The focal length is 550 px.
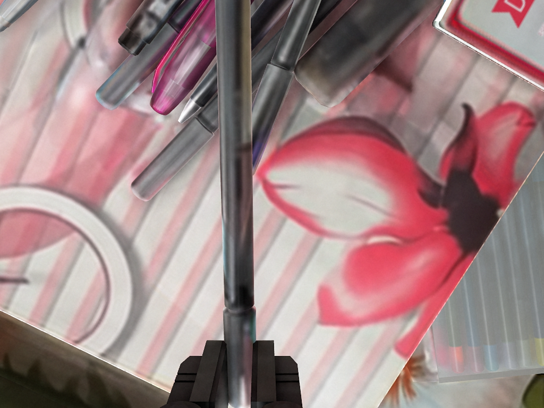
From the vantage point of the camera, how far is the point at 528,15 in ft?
0.64

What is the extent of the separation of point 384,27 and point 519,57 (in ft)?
0.16

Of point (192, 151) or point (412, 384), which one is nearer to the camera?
point (192, 151)

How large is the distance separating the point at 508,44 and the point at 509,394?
1.087ft

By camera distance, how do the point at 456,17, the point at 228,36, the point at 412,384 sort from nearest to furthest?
the point at 228,36
the point at 456,17
the point at 412,384

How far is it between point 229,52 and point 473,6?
0.10 meters

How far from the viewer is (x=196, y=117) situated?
0.21m

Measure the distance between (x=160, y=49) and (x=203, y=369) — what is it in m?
0.11

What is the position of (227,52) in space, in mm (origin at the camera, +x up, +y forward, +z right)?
(39, 144, -12)

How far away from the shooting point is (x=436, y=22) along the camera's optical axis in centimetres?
19.6

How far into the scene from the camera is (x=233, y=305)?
16.7 centimetres

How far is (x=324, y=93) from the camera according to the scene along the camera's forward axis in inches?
8.02

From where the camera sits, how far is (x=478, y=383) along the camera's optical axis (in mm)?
442

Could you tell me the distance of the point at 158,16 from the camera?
19.2cm

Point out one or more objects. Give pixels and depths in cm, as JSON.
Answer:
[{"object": "magenta pen", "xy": [194, 60], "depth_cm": 19.7}, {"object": "black dotted pen", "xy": [145, 15], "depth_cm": 19.2}, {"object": "dark grey case", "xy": [327, 60], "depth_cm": 20.1}, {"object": "dark grey pen", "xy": [150, 180], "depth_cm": 21.0}]

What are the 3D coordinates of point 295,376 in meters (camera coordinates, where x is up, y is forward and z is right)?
(-0.050, 0.161, 0.007)

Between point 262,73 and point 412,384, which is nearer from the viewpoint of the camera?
point 262,73

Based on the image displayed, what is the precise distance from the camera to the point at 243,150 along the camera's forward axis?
0.15m
